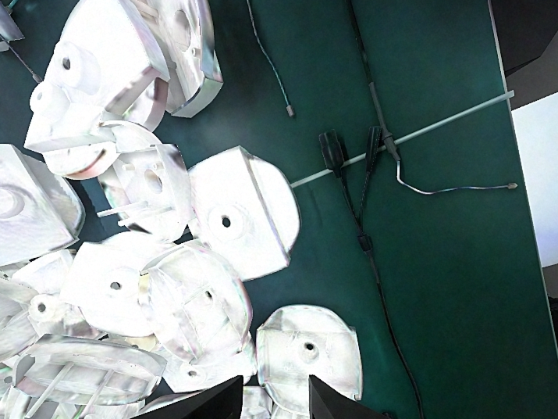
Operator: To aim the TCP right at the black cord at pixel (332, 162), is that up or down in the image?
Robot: Up.
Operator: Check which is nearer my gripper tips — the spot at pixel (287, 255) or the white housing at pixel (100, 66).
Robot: The spot at pixel (287, 255).
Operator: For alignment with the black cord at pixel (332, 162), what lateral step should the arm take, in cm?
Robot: 4.3 cm to the right.
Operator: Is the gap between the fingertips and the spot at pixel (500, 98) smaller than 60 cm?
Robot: Yep.
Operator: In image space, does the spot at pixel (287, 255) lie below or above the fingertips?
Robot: Above.
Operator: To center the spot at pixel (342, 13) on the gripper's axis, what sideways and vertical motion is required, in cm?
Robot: 4.9 cm to the right; 25.9 cm up.
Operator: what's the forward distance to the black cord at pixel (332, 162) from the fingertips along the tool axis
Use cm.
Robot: 6.1 cm.
